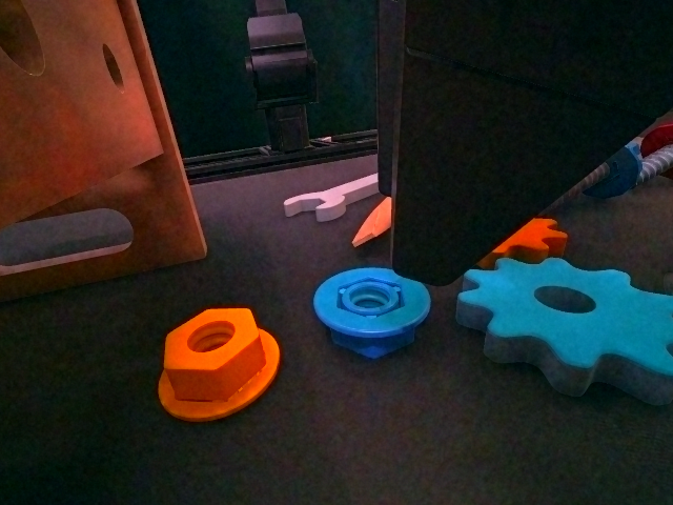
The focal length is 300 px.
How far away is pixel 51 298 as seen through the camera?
13.4 centimetres

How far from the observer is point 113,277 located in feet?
0.481

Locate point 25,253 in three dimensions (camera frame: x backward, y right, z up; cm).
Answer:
(-19.7, -22.3, -0.1)

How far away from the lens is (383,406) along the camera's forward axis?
7.3 cm

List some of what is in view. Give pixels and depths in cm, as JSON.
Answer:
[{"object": "wrench", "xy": [332, 203], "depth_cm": 19.7}, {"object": "blue nut", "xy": [392, 309], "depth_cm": 8.8}, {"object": "blue gear", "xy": [593, 337], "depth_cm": 7.6}]

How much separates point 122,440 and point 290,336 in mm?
50

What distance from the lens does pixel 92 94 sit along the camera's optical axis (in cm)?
7.0

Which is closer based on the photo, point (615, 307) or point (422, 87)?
point (422, 87)

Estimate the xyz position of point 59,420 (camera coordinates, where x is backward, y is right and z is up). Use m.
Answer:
(-0.074, -0.074, -0.045)

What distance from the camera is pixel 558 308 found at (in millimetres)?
99

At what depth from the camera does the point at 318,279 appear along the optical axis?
0.429 feet

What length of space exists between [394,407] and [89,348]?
0.104m

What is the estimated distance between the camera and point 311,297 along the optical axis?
4.66 inches

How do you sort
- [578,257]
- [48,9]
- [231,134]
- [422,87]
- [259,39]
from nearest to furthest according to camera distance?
[422,87], [48,9], [578,257], [259,39], [231,134]

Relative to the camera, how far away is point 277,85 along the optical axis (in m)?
0.369

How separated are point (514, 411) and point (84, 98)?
0.121 m

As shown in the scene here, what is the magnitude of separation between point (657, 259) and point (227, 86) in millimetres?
625

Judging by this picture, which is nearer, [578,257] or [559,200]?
[578,257]
